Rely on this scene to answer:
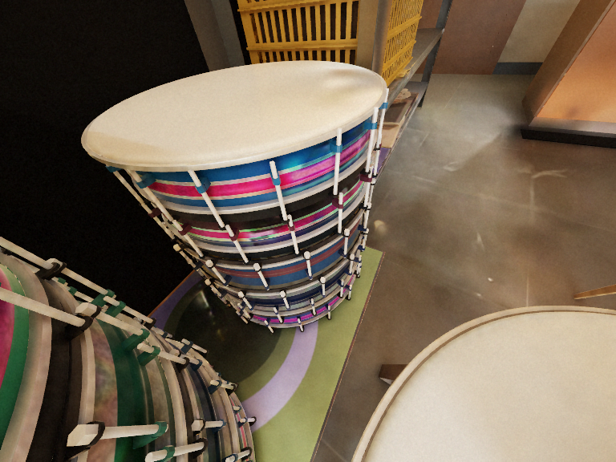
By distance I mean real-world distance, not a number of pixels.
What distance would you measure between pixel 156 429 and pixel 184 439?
0.063 metres

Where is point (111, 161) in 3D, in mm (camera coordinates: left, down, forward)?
(220, -78, 231)

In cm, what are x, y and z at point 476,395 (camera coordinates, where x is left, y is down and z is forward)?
(-12.9, 12.6, 15.8)

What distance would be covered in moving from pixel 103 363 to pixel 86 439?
0.075 m

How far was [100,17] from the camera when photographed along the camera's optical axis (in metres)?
0.386

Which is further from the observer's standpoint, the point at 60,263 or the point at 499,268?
the point at 499,268

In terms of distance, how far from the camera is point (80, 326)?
0.158 metres

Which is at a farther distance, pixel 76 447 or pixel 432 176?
pixel 432 176

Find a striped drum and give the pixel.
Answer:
[260,236]

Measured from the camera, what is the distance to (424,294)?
70.5 centimetres

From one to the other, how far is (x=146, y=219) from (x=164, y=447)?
55.0cm

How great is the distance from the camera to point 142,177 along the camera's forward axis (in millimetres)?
245

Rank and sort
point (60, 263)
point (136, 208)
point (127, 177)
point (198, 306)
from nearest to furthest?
point (60, 263) → point (127, 177) → point (136, 208) → point (198, 306)

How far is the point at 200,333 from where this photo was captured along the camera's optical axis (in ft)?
1.952

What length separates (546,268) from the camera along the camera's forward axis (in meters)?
0.729

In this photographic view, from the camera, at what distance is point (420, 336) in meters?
0.622

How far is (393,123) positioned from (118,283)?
134.8cm

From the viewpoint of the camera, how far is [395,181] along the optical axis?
113.2 cm
